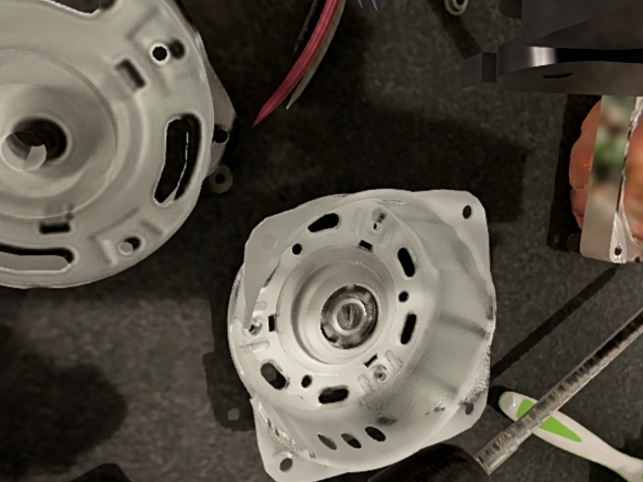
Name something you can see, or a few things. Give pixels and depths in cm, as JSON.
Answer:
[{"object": "motor housing", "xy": [330, 339], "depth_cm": 17.4}]

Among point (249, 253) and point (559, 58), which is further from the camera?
point (249, 253)

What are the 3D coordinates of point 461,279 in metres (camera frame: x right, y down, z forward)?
(0.045, 0.013, 0.184)

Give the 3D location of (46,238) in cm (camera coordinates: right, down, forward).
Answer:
(-6.2, -0.1, 11.6)

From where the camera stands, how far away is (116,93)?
10.6 centimetres

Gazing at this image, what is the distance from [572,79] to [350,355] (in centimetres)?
12.5

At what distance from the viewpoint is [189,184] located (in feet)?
0.395

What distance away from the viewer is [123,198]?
0.117m

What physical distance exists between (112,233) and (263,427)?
0.215ft

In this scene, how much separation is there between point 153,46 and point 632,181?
17.2 cm

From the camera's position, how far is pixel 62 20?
96mm

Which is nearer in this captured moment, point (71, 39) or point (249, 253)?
point (71, 39)

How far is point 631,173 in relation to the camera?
200mm

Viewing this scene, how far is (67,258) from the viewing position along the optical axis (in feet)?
0.394

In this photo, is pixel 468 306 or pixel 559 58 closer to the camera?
pixel 559 58

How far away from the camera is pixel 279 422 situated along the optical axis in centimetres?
15.7

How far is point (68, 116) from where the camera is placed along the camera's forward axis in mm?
101

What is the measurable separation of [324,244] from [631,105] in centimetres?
12.0
